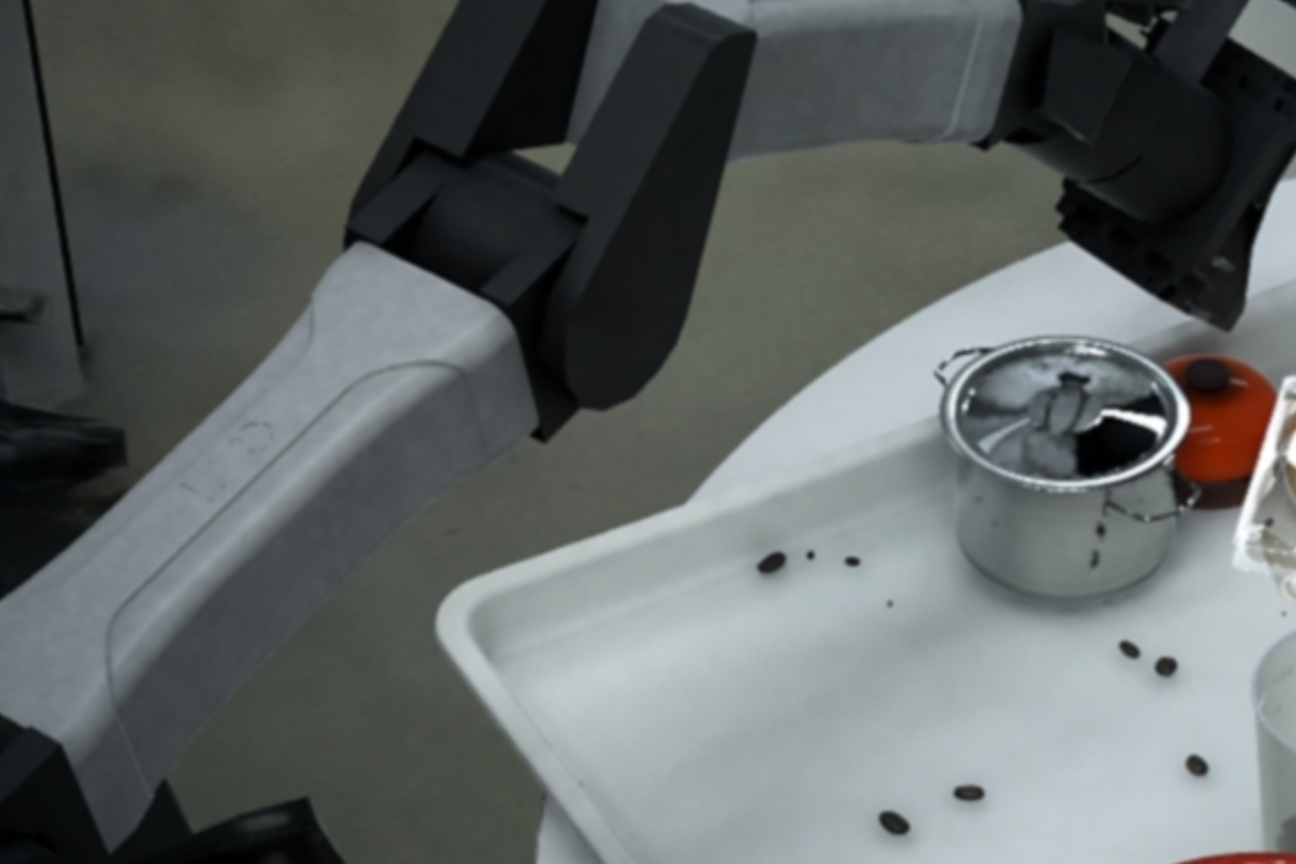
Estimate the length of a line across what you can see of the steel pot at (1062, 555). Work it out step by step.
True span: about 8.9 cm
Opposite edges: (955, 528), (1175, 525)
Span in pixels = sqrt((1175 - 955)^2 + (528 - 525)^2) = 220 px
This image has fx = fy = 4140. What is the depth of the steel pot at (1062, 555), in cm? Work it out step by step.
Distance = focal length * true span / span in pixels = 4140 * 8.9 / 220 = 167.5 cm
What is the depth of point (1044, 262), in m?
1.848
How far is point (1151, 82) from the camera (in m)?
1.548
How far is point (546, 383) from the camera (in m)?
1.271
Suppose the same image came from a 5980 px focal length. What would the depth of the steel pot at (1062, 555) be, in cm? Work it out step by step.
Distance = focal length * true span / span in pixels = 5980 * 8.9 / 220 = 241.9 cm
